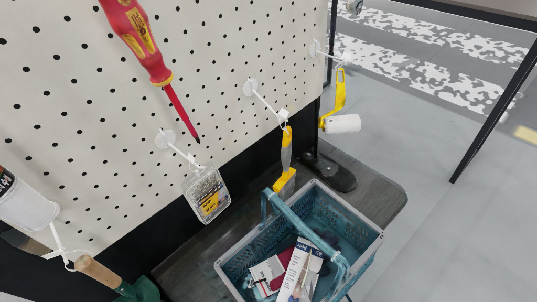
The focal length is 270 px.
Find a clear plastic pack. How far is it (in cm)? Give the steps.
Pixel: (214, 198)
Endpoints: (186, 199), (221, 177)
Size in the image = √((221 − 186)² + (199 − 177)²) = 41 px
Real size ≈ 6.6 cm
Depth = focal length × real size ÷ size in the image = 270 × 6.6 ÷ 41 = 43.5 cm
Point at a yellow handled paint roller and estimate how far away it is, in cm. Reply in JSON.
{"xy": [354, 126], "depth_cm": 63.0}
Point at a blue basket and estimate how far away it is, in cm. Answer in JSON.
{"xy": [339, 265], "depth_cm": 41.4}
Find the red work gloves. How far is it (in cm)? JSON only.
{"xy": [270, 275], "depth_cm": 63.9}
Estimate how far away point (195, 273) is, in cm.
68.2
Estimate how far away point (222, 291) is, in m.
0.649
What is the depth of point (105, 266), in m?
0.564
